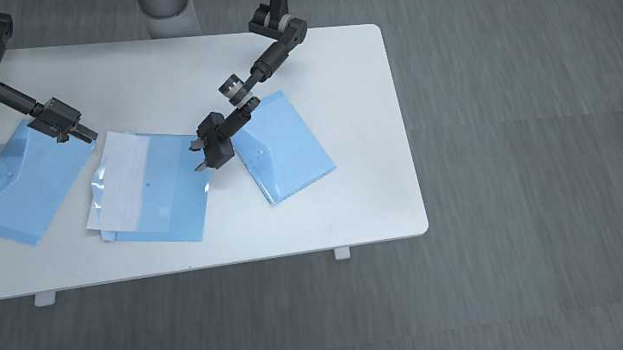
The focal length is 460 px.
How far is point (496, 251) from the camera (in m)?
2.182
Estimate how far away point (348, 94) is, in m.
1.549
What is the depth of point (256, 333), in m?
1.928
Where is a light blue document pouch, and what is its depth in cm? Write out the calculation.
Location: (286, 143)
Edges: (246, 168), (308, 127)
Apparent size = √((308 − 246)² + (168 − 127)²) = 74 px
True size ≈ 23.9 cm
Depth = focal length × true size ÷ apparent size = 460 × 23.9 ÷ 74 = 148.6 cm
